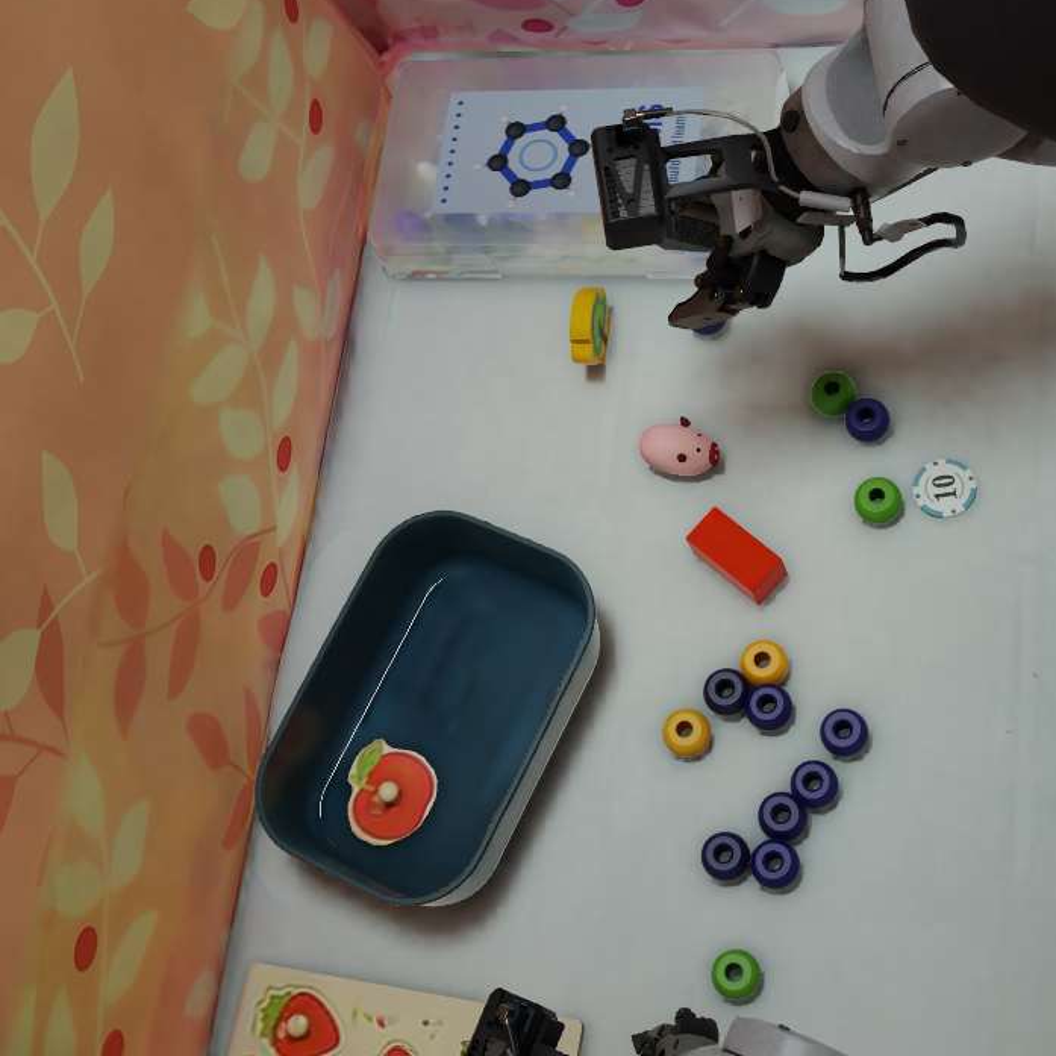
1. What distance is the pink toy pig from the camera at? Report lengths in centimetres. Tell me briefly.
The pink toy pig sits about 130 cm away.
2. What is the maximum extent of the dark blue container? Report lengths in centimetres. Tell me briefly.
Probably 25 cm.
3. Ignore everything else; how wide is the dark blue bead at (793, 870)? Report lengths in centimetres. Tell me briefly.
My estimate is 3 cm.
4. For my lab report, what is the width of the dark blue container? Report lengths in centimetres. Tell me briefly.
Maybe 17 cm.
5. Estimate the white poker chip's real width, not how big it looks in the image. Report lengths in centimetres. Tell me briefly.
Something like 4 cm.
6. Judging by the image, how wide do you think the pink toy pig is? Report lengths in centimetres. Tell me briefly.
Around 5 cm across.
